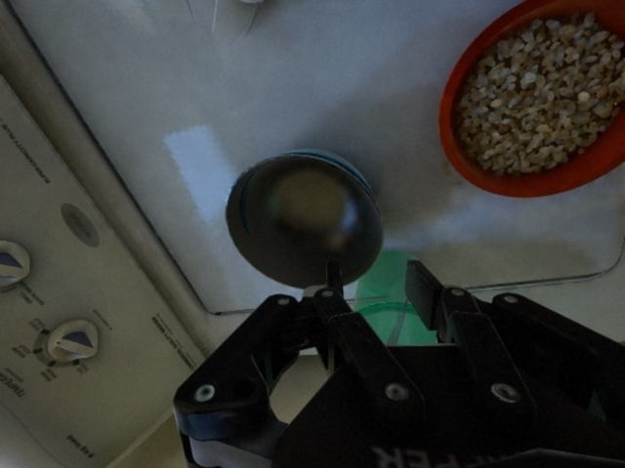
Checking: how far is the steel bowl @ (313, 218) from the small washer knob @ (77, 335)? 10.1 inches.
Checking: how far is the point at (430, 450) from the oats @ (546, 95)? 8.2 inches.
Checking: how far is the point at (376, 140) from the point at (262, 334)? 7.1 inches.
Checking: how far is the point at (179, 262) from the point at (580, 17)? 15.3 inches.
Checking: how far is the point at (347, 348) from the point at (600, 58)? 8.6 inches.
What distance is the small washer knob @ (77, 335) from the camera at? 11.1 inches.
